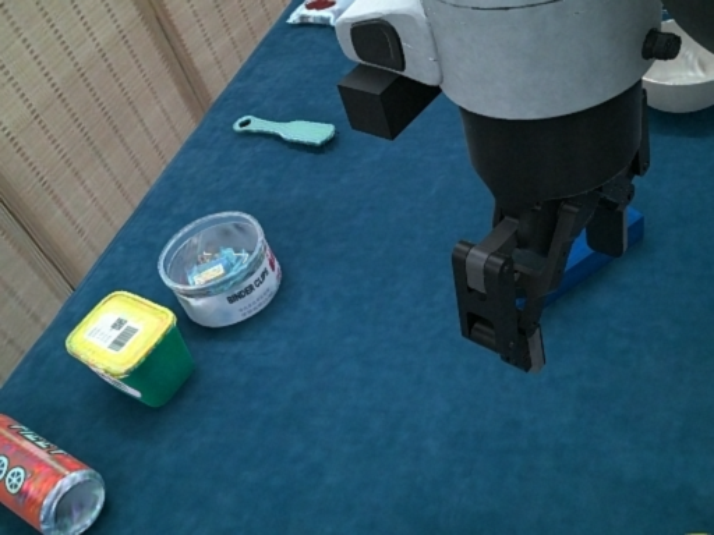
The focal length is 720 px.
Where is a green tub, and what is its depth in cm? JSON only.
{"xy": [169, 378], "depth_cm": 64.7}
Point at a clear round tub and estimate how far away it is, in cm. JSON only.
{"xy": [202, 307], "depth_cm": 68.5}
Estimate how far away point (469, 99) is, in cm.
27.5
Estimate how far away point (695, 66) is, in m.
0.77
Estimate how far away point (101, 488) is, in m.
0.58
